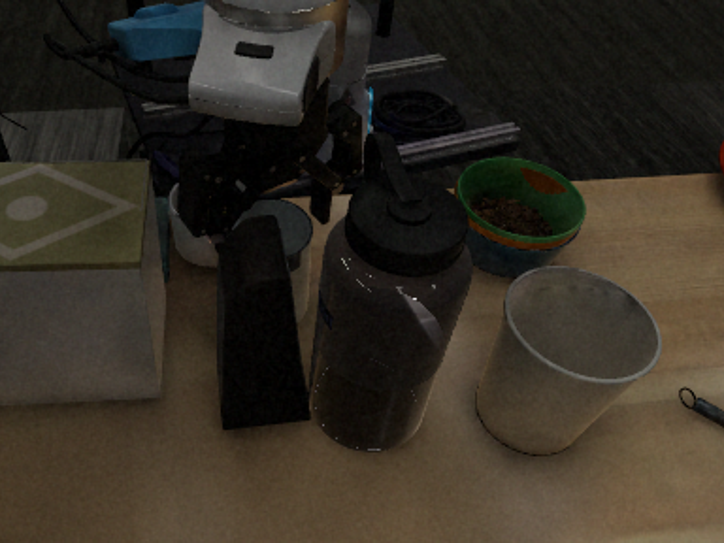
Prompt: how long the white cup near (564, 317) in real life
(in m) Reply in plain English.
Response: About 0.144 metres, I think.

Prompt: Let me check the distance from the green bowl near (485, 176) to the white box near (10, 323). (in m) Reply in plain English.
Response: ~0.465 metres

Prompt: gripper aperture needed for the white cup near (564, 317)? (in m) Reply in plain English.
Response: My estimate is 0.096 metres.

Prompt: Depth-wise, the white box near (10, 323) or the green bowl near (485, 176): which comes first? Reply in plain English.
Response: Looks like the white box.

